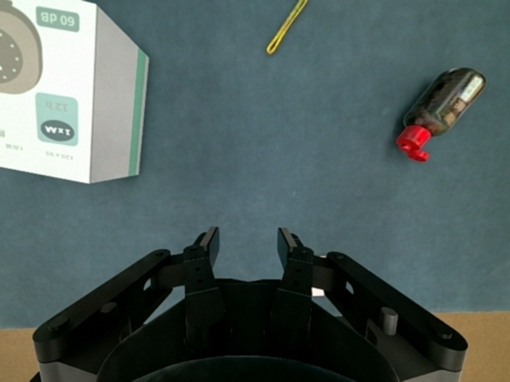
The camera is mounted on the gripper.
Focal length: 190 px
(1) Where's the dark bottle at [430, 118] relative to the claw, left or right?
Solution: Compared with the jaws, the dark bottle at [430, 118] is off to the right.
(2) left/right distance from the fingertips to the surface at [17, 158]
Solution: Compared with the fingertips, the surface at [17, 158] sits off to the side by 231 mm to the left.
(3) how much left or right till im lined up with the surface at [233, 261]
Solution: To be in line with the surface at [233, 261], the fingertips should slide 26 mm to the left.
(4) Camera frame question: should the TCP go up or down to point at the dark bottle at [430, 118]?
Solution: In the camera picture, the vertical way to aim at the dark bottle at [430, 118] is up.
